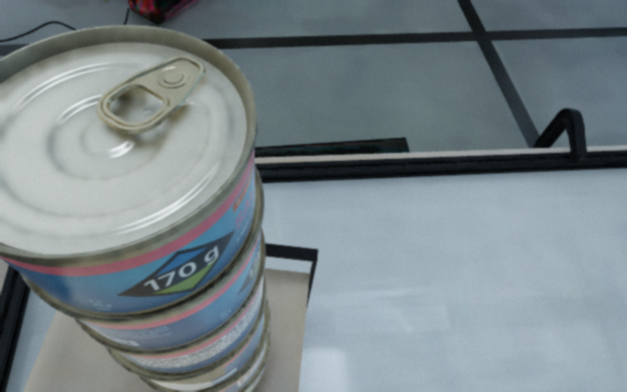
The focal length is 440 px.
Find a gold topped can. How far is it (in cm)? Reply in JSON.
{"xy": [118, 208], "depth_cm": 11.2}
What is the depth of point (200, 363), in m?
0.200
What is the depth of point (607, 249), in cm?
58.4
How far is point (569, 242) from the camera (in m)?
0.586
